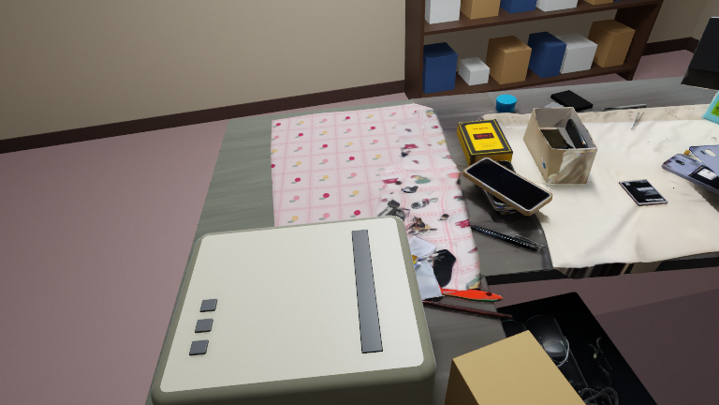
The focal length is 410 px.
1. Report the depth value at the pink patterned cloth at [376, 168]. Measure in inches. Just the number.
40.3
2. Depth estimate for the cardboard box at [567, 159], please. Measure in inches. Just the number.
35.3
3. I want the one farther from the camera, the dark red brush handle at [494, 314] or the spot at pixel [315, 172].
spot at pixel [315, 172]
4. How far from the camera would you say the blue-grey phone back cover at [706, 158] is in inches? Just the number.
33.7
